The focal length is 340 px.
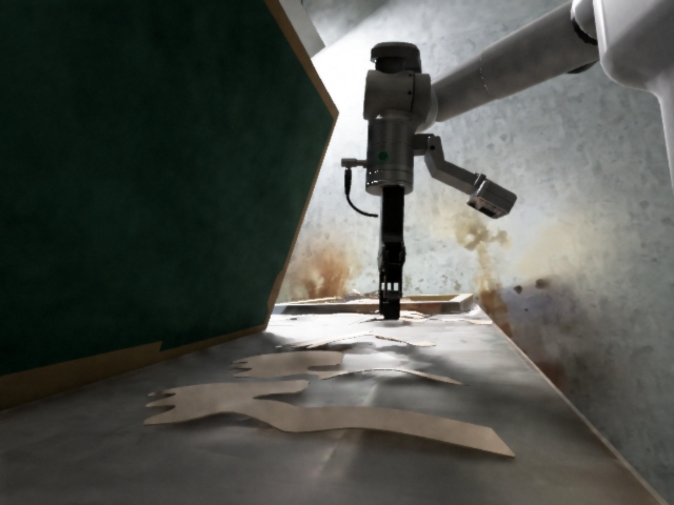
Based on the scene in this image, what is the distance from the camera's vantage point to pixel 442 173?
0.391 m

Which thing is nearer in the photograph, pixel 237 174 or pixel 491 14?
pixel 237 174

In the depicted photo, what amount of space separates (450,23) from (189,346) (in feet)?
5.369

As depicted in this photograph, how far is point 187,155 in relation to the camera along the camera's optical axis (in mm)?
304

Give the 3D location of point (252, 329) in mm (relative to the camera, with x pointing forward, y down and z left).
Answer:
(553, 127, 139)

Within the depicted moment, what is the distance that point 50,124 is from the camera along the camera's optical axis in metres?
0.200

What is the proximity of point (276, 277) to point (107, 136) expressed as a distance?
36.3 cm

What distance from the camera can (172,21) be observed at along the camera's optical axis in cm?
24.8

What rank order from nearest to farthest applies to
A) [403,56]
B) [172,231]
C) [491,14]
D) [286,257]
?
1. [172,231]
2. [403,56]
3. [286,257]
4. [491,14]

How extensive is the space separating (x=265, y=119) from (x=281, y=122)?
0.119 ft

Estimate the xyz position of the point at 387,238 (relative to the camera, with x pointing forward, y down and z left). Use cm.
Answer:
(37.8, -1.6, -5.6)

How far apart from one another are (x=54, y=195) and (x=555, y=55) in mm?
608

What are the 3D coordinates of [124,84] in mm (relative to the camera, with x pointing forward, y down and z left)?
(232, -115, 145)

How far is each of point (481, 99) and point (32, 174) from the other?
62.4cm

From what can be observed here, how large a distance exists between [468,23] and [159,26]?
157.0 cm

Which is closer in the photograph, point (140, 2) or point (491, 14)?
point (140, 2)

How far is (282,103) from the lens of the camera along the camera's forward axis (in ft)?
1.358

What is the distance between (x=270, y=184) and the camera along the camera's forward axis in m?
0.451

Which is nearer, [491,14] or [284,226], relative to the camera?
[284,226]

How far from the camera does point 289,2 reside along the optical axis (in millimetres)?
1451

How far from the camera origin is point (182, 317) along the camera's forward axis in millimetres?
376

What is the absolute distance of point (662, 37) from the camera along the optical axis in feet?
0.913

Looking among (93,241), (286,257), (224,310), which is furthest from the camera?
(286,257)
